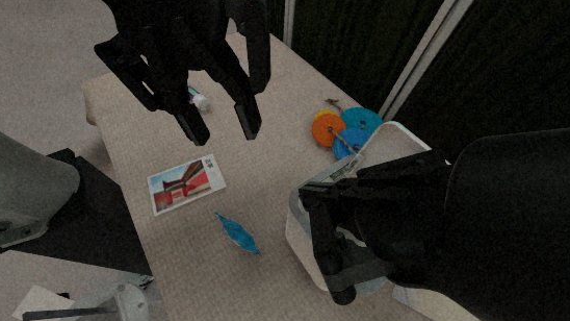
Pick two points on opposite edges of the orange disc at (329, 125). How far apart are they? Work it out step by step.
True size ≈ 8.7 cm
Endpoints: (316, 142), (337, 115)
Size in pixels = √((337 - 316)² + (142 - 115)²) = 34 px
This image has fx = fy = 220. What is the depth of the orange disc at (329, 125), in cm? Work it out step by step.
Depth = focal length · true size / size in pixels = 220 · 8.7 / 34 = 56.3 cm
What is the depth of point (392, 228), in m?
0.097
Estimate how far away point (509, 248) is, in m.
0.061
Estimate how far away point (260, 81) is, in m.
0.161
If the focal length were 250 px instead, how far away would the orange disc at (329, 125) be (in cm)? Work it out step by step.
Depth = focal length · true size / size in pixels = 250 · 8.7 / 34 = 64.0 cm
